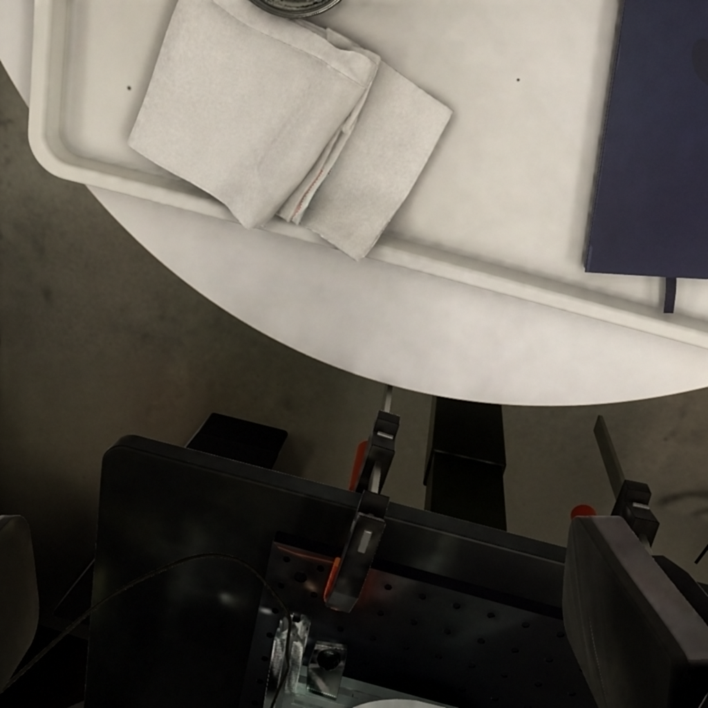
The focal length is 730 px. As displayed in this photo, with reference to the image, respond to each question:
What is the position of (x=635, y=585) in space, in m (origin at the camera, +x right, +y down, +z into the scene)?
(0.035, 0.029, 0.092)

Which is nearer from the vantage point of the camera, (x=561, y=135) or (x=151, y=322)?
(x=561, y=135)

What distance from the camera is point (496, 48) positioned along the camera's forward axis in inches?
20.40

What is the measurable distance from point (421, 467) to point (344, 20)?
3.654 feet

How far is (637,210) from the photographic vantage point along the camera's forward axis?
1.731 ft

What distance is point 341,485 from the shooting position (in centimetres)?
156.8

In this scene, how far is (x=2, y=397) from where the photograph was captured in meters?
1.61

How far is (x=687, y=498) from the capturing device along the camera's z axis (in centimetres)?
145.8

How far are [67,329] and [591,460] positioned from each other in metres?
1.10

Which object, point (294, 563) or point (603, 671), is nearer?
point (603, 671)

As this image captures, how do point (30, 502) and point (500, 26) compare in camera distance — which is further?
point (30, 502)

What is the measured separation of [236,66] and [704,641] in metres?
0.52

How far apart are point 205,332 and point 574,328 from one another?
1.00 metres

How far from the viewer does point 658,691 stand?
0.08 metres

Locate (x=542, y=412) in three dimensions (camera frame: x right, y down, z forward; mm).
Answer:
(368, 114, 1432)

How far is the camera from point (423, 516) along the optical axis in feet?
1.75

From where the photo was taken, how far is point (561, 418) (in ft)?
4.69
